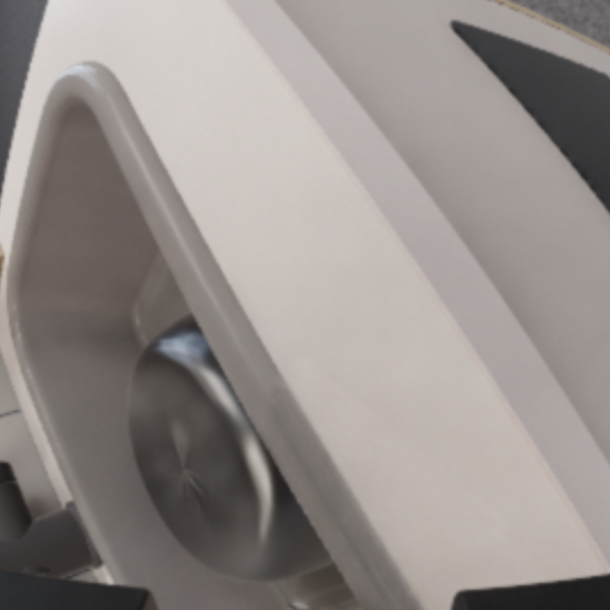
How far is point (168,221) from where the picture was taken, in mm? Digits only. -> 148
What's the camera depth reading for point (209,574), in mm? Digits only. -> 265
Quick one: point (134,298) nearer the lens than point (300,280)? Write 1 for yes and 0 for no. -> 0
